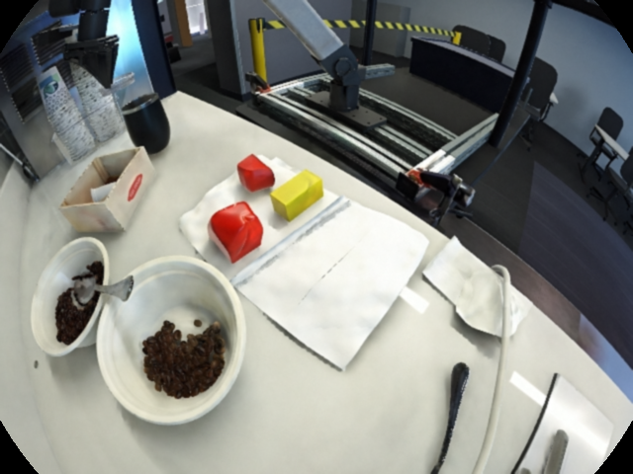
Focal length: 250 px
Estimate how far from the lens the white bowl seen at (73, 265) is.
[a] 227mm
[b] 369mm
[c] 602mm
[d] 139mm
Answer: a
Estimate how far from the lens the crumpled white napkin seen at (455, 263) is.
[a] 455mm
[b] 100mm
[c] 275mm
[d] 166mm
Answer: c
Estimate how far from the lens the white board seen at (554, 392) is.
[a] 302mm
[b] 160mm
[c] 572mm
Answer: b
